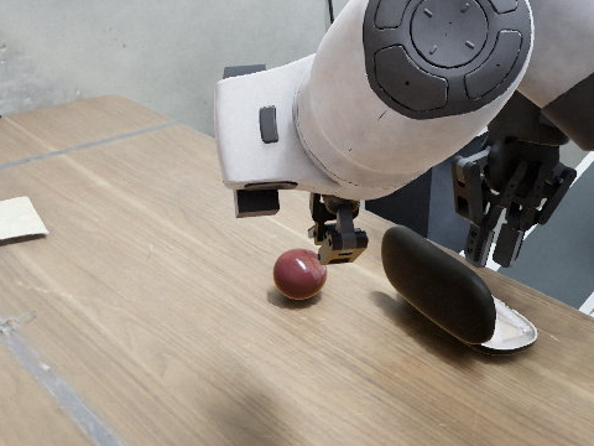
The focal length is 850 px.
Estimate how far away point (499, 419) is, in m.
0.697
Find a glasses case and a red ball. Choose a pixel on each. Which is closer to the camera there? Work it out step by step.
Glasses case: pixel (472, 307), depth: about 73.6 cm
Red ball: pixel (293, 273), depth: about 84.7 cm
Comparison: 73.6 < 84.7
Closer to the camera: glasses case
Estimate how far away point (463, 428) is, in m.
0.688
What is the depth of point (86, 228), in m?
1.046
